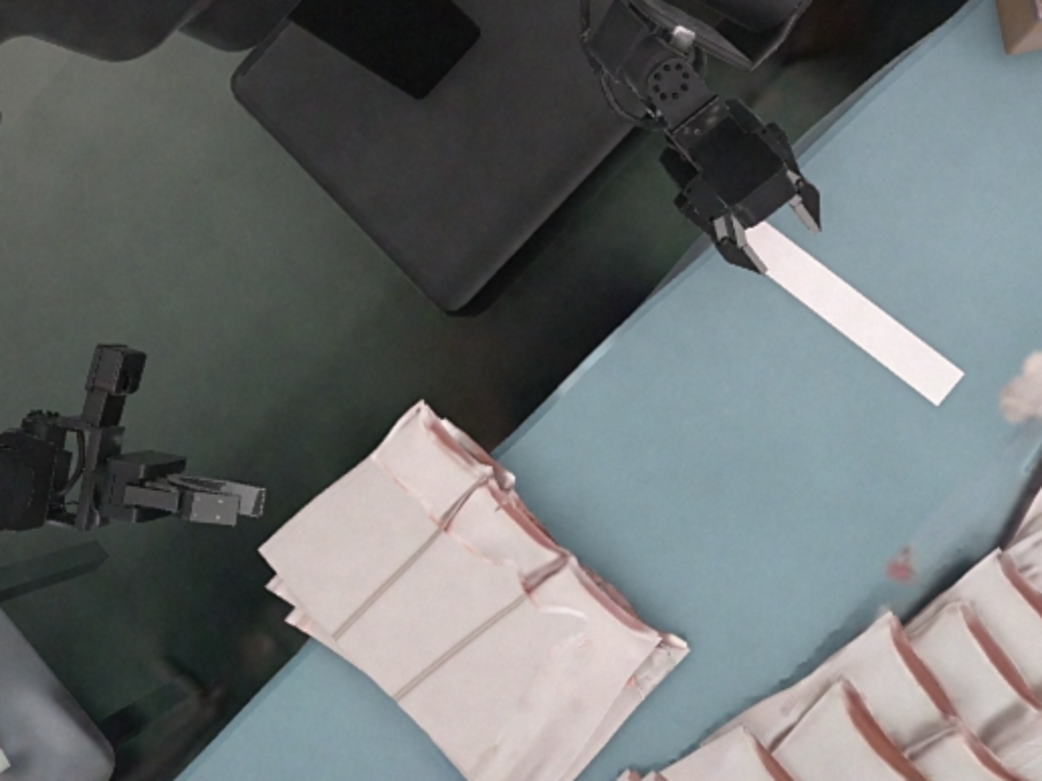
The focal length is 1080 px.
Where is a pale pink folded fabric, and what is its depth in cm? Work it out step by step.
Position in the image: (435, 624)
Opposite edges: (339, 479), (592, 732)
Size in the image = √((592 - 339)² + (732 - 479)²) = 358 px
Physical size ≈ 31.3 cm
Depth = focal length × physical size / size in the image = 1080 × 31.3 / 358 = 94.4 cm
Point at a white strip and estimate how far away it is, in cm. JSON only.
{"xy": [903, 362], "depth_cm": 92.4}
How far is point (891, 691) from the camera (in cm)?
86.4
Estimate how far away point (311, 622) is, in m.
1.017
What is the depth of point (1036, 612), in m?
0.834
